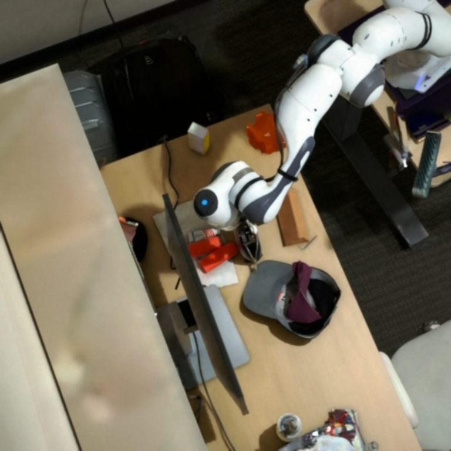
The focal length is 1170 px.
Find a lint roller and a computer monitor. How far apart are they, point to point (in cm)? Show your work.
Lint roller: at (286, 431), depth ≈ 310.5 cm
Computer monitor: at (175, 316), depth ≈ 292.7 cm
Difference across the image ≈ 43.0 cm
Depth difference = 310.5 - 292.7 = 17.8 cm
Straight-line distance = sqrt(difference across the image^2 + depth difference^2) = sqrt(43.0^2 + 17.8^2) = 46.5 cm
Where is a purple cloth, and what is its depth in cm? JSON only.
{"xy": [302, 312], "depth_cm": 327.0}
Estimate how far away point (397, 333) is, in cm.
406.5
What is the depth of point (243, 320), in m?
3.304
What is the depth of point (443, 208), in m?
4.191
